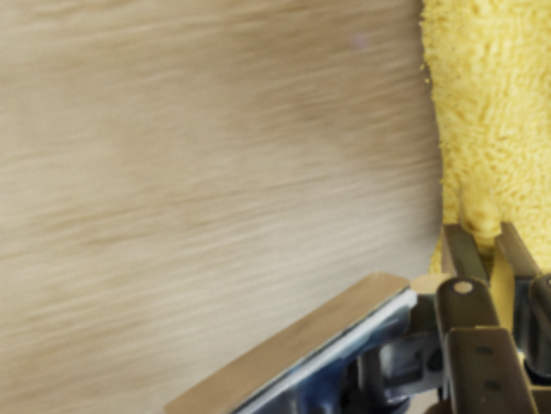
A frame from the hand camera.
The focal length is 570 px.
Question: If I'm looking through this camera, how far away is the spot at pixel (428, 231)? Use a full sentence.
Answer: The distance from the camera to the spot at pixel (428, 231) is 6.7 in.

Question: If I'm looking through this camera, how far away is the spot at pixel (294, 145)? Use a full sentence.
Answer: The distance from the camera to the spot at pixel (294, 145) is 6.1 in.

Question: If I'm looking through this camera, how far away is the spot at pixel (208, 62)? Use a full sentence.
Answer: The distance from the camera to the spot at pixel (208, 62) is 5.7 in.

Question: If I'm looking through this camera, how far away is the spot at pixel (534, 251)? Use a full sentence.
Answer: The distance from the camera to the spot at pixel (534, 251) is 6.3 in.

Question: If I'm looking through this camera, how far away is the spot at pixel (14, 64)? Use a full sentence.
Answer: The distance from the camera to the spot at pixel (14, 64) is 5.6 in.

